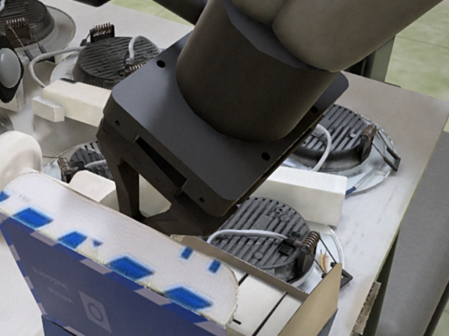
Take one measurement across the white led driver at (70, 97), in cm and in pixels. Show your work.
True size ≈ 2.9 cm
Opposite edges: (66, 116), (75, 81)
Size in the image = sqrt((75 - 66)^2 + (116 - 81)^2) = 36 px
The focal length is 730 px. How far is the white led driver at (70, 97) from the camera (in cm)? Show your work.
Distance = focal length * true size / size in the image = 730 * 2.9 / 36 = 58.8 cm
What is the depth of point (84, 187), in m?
0.476
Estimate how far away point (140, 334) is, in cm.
30.1
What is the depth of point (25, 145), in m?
0.506
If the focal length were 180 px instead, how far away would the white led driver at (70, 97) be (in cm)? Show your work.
Distance = focal length * true size / size in the image = 180 * 2.9 / 36 = 14.5 cm
